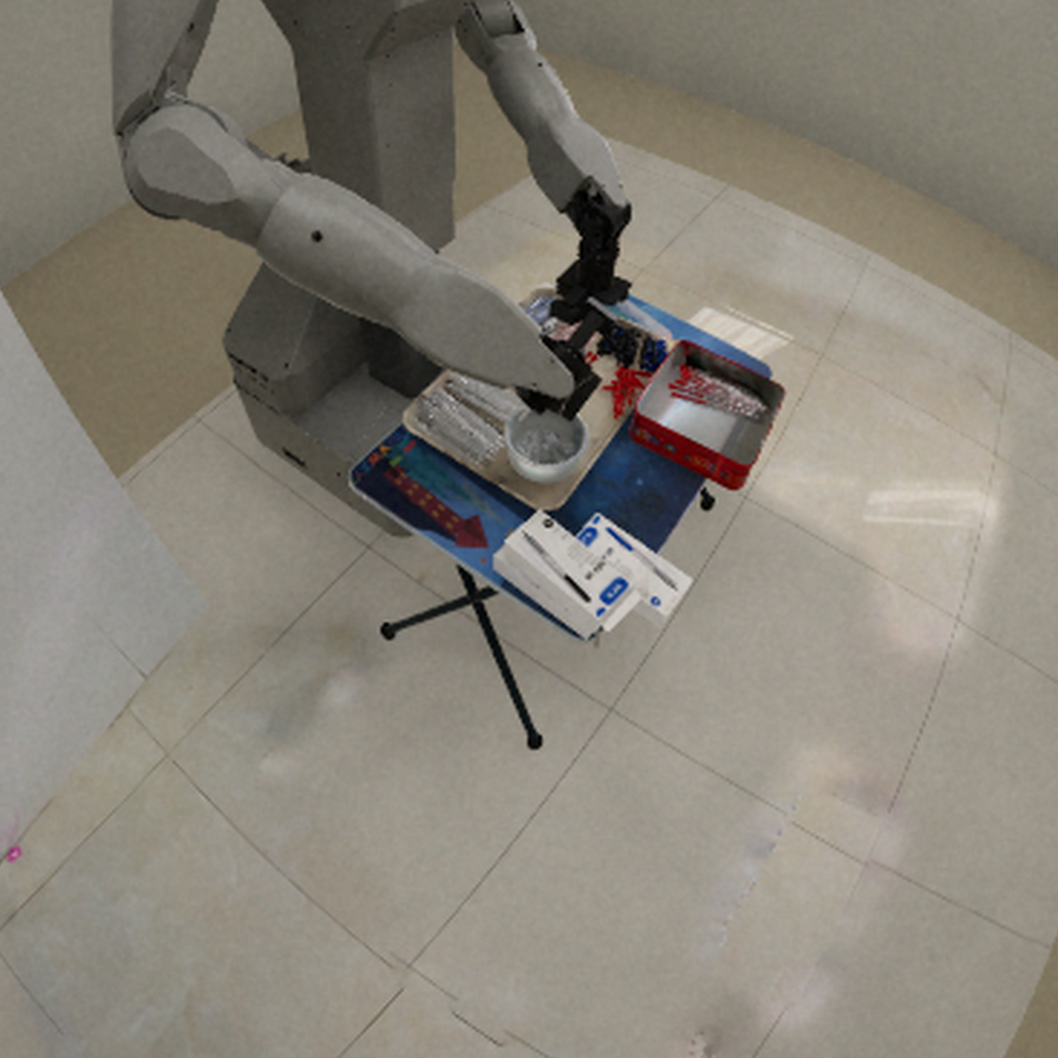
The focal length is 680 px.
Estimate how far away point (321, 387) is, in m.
1.327
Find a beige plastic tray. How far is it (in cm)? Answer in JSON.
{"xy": [601, 422], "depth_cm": 101.3}
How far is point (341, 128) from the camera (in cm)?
88.2
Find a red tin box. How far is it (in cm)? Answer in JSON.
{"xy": [722, 442], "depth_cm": 98.9}
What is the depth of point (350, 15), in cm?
72.6
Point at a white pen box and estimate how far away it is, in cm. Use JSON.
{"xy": [563, 552], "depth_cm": 79.7}
